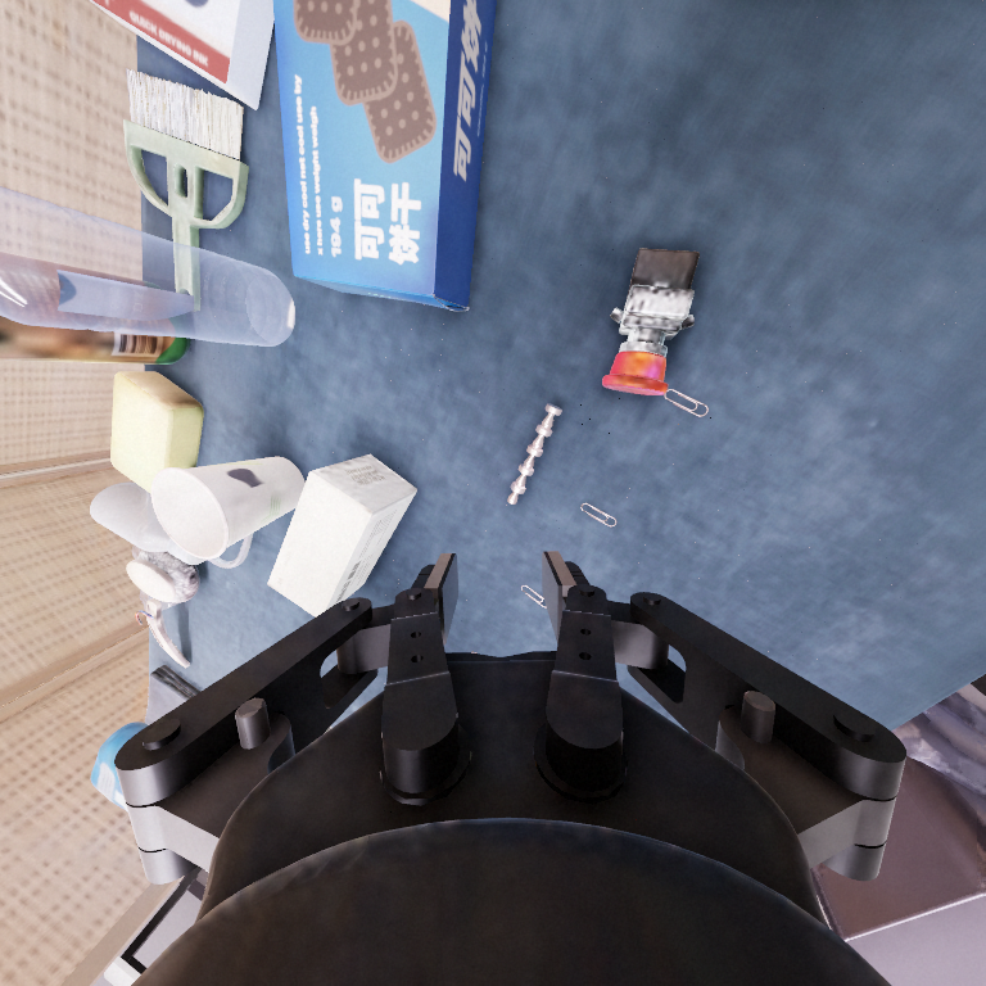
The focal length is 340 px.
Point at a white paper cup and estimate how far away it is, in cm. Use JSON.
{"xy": [216, 518], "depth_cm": 30.0}
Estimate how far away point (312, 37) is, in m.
0.169
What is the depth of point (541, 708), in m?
0.067
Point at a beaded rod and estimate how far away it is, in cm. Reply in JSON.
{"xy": [525, 470], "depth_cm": 24.8}
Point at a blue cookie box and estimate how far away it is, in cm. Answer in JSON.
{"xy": [388, 78], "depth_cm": 16.5}
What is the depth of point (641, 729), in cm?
6.2
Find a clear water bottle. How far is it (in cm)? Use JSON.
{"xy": [96, 281], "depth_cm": 16.5}
